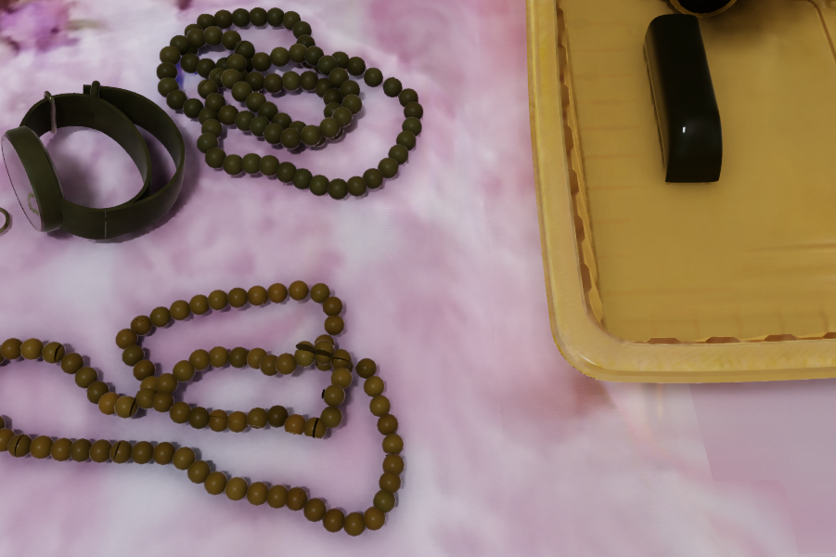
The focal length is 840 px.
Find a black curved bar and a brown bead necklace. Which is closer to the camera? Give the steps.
Black curved bar: pixel (684, 121), depth ≈ 33.7 cm
Brown bead necklace: pixel (160, 400), depth ≈ 28.7 cm
Compare the depths: 28.7 < 33.7
Closer: brown bead necklace
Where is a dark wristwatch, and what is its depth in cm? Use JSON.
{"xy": [100, 110], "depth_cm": 33.5}
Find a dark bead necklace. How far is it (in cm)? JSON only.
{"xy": [236, 70], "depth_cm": 35.6}
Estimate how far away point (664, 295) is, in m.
0.324
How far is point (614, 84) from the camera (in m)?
0.374
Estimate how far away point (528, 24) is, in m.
0.310
